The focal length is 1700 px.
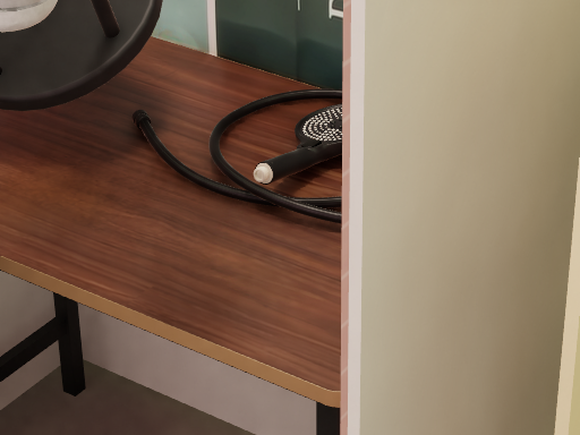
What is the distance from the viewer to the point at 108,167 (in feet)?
7.544

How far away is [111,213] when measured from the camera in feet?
7.210

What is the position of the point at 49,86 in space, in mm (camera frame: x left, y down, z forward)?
(319, -174, 2258)

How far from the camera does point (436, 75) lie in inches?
66.50

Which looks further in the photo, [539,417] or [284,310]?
[539,417]

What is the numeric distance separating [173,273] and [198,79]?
0.515 m

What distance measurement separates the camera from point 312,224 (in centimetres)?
216.9

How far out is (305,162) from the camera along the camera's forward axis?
7.365 ft

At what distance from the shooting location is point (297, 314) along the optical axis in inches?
78.77

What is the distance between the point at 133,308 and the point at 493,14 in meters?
0.569

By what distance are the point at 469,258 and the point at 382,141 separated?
305 millimetres

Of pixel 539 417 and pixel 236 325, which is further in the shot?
pixel 539 417

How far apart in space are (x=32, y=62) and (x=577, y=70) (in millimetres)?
748

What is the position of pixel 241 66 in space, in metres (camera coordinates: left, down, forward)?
(0.072, -0.227, 2.551)

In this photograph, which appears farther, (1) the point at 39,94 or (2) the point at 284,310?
(1) the point at 39,94

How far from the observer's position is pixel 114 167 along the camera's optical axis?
2299mm

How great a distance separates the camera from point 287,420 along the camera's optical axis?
9.555 feet
